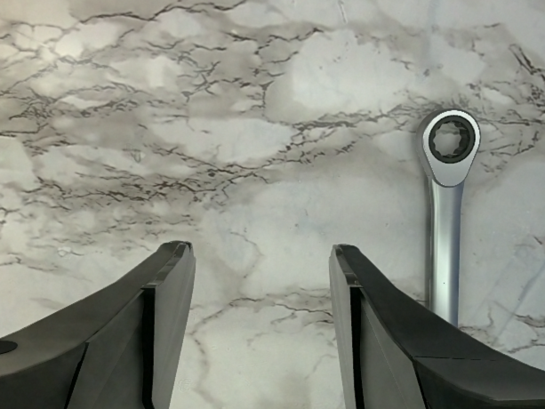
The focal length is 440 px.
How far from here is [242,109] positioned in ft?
0.778

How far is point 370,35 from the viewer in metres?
0.233

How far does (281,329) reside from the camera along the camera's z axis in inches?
10.36

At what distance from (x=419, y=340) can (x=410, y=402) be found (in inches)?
0.47

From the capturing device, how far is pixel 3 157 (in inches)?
9.28

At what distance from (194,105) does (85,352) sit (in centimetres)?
18.0

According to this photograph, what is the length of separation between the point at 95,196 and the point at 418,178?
182mm

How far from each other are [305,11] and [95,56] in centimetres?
11.2

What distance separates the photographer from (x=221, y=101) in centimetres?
23.6

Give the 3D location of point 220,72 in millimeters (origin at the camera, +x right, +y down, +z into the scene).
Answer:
(-27, -70, 233)

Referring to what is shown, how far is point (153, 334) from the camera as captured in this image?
10.3cm

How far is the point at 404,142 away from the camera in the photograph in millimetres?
245

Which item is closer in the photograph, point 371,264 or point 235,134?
point 371,264

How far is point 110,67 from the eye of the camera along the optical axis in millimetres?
229

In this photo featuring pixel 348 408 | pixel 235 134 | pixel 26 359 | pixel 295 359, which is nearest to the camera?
pixel 26 359

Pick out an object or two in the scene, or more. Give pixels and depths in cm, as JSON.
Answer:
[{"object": "ratchet wrench", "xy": [447, 195], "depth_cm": 24.2}]

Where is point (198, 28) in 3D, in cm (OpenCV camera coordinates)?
(-3.8, -9.2, 22.8)

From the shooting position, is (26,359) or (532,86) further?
(532,86)
